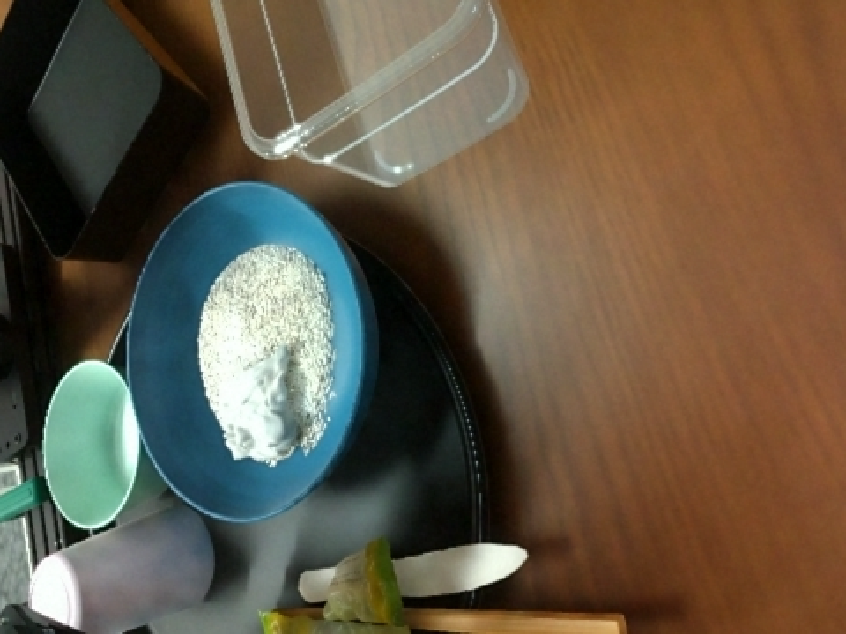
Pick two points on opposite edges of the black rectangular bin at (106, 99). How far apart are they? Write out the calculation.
Physical size: about 19.2 cm
Edges: (23, 203), (135, 19)
Size in the image = sqrt((135 - 23)^2 + (203 - 19)^2) = 215 px
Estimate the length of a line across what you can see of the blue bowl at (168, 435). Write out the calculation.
Physical size: about 20.5 cm
Edges: (252, 181), (252, 520)
Size in the image = 520 - 181 = 339 px
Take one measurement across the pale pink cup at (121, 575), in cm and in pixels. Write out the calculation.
Physical size: about 6.5 cm
Edges: (104, 531), (141, 624)
Size in the image = sqrt((141 - 104)^2 + (624 - 531)^2) = 100 px
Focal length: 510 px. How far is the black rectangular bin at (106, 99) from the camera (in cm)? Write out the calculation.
Distance from the camera = focal length * physical size / size in the image = 510 * 19.2 / 215 = 45.5 cm
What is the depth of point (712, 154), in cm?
24.4
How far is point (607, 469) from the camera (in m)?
0.26
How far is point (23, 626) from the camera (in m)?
0.24
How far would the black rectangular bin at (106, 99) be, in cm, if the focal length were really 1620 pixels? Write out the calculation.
Distance from the camera = focal length * physical size / size in the image = 1620 * 19.2 / 215 = 144.7 cm
